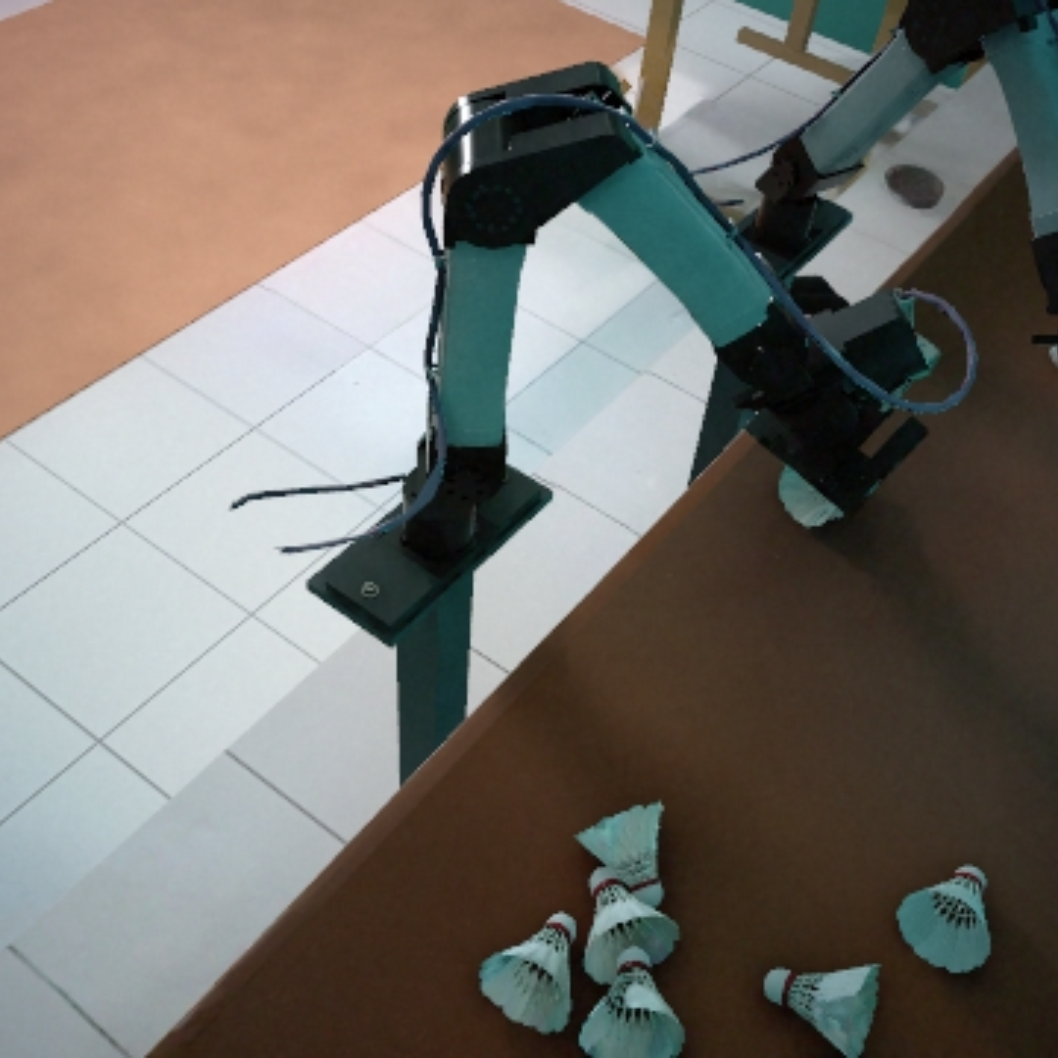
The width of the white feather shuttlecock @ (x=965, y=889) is 2.4in.
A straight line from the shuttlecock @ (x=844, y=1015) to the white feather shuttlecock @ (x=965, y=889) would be 5.7in long.
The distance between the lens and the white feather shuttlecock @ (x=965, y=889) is 34.5in.
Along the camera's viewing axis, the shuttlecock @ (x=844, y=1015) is 31.4in out.
